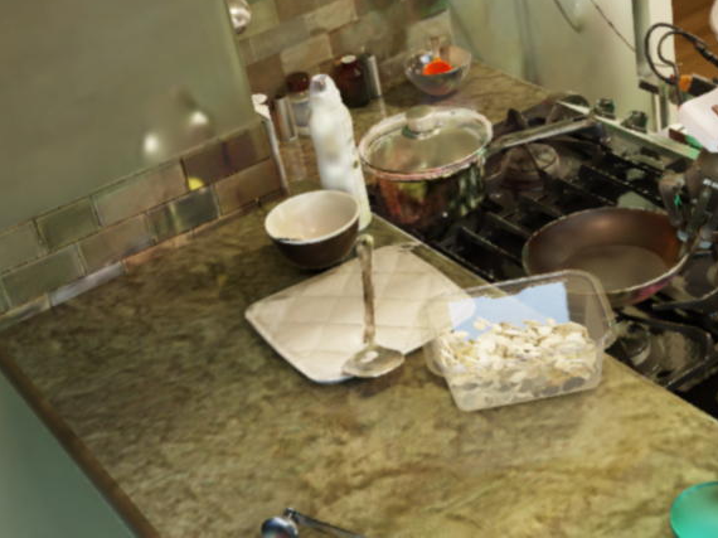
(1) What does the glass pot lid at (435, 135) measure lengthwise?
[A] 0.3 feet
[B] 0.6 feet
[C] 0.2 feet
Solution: B
